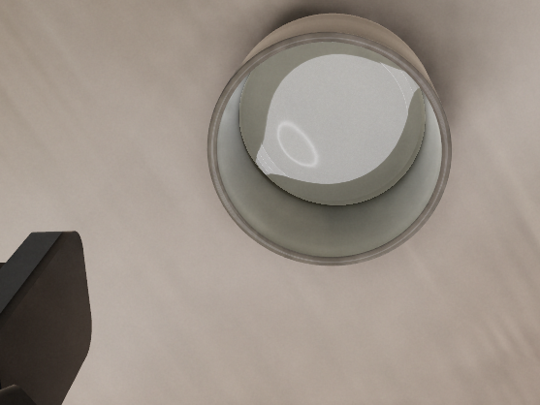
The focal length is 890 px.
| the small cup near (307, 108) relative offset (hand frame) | Left: 9 mm, up: 4 mm, forward: 88 mm |
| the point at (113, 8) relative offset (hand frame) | Left: 62 mm, up: 28 mm, forward: 99 mm |
